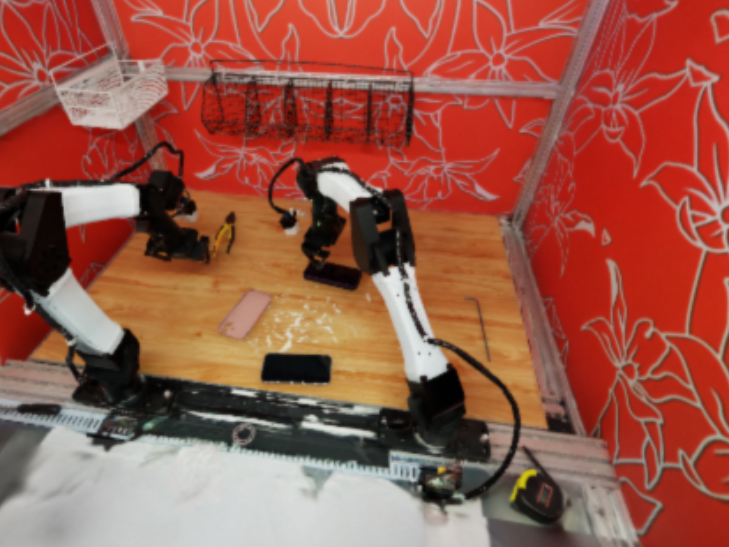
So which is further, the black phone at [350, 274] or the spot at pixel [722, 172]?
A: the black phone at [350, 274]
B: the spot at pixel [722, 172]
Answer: A
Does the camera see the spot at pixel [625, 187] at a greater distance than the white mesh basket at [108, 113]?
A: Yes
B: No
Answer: B
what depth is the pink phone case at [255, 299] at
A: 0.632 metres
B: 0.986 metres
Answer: B
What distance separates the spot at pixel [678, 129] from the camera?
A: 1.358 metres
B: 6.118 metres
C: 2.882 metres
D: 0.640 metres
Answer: D
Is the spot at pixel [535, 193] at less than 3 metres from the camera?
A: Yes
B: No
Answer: A
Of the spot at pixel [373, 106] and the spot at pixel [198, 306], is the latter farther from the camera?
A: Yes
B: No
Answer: B
